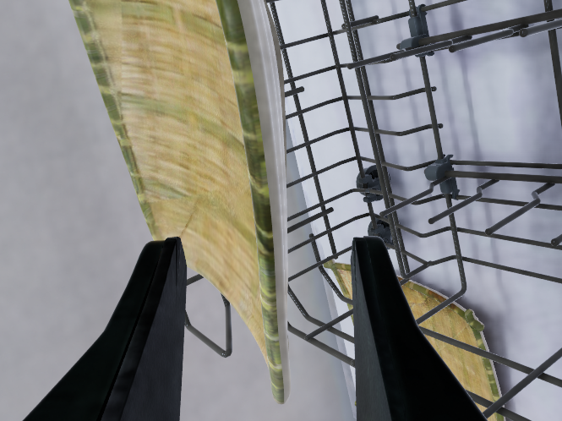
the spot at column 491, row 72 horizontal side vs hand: right
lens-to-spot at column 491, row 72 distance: 419 mm
